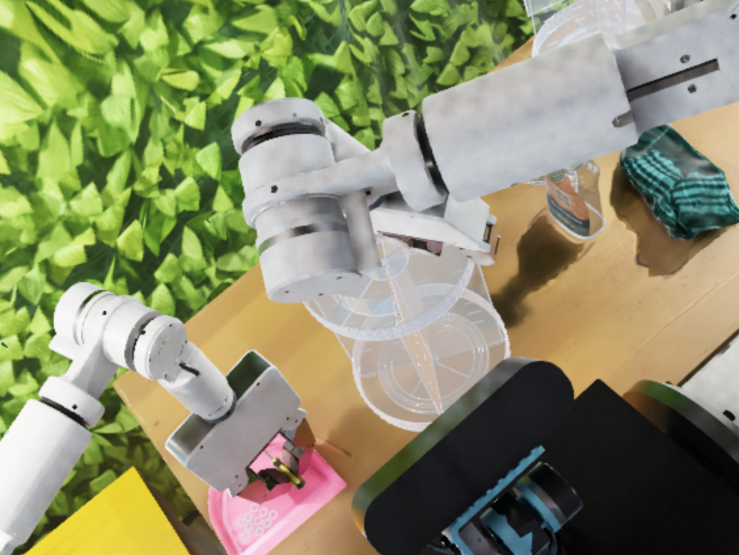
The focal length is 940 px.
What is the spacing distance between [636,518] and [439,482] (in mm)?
206

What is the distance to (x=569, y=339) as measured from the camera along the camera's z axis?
53.81 inches

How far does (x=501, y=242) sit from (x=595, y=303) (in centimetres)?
18.4

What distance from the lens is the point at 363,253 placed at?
0.622 metres

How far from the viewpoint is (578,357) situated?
4.422ft

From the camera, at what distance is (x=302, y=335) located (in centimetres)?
149.4

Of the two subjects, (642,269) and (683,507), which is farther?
(642,269)

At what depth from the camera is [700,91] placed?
0.581 metres

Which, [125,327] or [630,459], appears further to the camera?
[125,327]

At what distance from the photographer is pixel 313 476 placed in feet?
4.448

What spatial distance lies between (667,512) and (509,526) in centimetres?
17.3

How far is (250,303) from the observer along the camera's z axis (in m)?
1.555

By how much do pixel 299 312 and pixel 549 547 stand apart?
0.946 meters

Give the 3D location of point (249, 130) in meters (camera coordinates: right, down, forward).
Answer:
(-0.081, -0.099, 0.635)

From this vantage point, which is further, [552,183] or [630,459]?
[552,183]

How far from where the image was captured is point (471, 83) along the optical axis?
597 millimetres

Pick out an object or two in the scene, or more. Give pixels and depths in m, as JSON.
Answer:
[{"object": "green plaid cloth", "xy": [674, 192], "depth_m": 1.371}]

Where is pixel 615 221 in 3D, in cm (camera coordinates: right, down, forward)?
(37.3, -8.6, 145.1)
